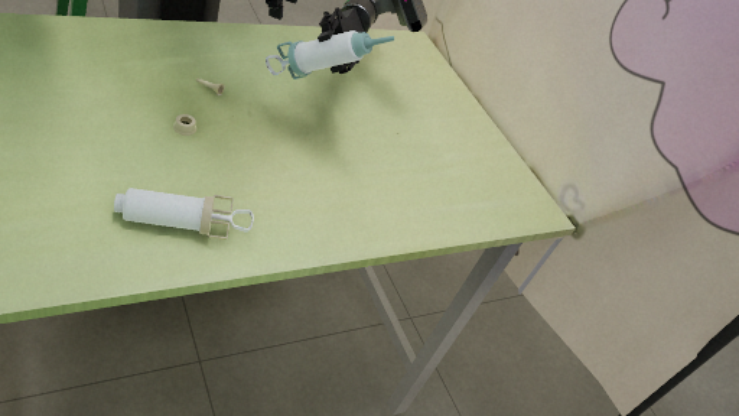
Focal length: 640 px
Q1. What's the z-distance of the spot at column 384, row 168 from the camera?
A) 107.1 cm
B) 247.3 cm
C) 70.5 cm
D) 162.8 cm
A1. A)

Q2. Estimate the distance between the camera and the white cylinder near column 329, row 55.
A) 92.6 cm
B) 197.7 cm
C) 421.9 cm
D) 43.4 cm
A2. A)

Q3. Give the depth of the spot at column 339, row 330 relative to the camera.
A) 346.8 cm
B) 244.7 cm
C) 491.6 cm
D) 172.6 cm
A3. D)

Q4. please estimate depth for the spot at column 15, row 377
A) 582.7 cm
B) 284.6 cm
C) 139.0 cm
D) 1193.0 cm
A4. C)

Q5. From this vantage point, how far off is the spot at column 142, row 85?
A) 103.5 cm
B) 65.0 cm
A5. A)

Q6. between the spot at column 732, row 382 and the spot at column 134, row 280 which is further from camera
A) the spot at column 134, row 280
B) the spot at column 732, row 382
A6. B)

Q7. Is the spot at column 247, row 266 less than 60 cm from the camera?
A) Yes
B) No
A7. B)

